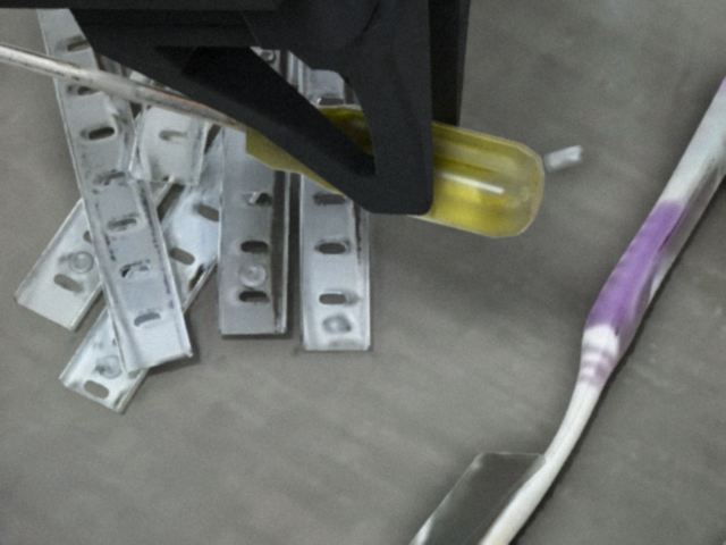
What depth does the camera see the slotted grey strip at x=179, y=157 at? 24.7 in
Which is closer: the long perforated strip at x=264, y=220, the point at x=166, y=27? the point at x=166, y=27
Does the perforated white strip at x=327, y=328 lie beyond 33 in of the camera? no
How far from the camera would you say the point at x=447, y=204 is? 21.0 in
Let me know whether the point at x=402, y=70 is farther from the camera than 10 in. yes
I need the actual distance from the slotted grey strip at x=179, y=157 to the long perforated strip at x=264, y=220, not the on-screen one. 1.0 in
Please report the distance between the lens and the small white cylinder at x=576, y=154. 24.7 in
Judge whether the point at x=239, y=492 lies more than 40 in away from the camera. no
